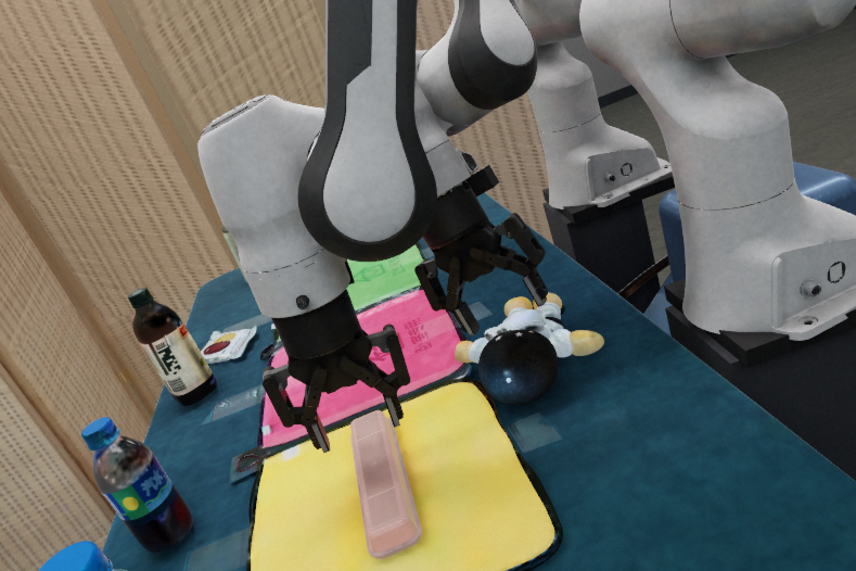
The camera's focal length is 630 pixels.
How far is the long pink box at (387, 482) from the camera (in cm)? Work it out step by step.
True size ≈ 5.2 cm
Edge pixels: (358, 490), (407, 477)
Size in the image = √((407 - 358)² + (490 - 477)²) = 51 px
Distance from the camera = focal length · true size / size in the image = 630 · 5.2 / 51 = 64.2 cm
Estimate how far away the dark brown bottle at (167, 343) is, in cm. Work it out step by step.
True size ≈ 16.7 cm
Edge pixels: (144, 305), (201, 399)
Size in the image = √((201 - 144)² + (399 - 305)²) = 110 px
Distance from the camera = focal length · true size / size in the image = 630 · 16.7 / 110 = 95.6 cm
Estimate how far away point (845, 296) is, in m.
0.645
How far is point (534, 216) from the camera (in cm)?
194.8
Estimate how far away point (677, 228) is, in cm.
97.8
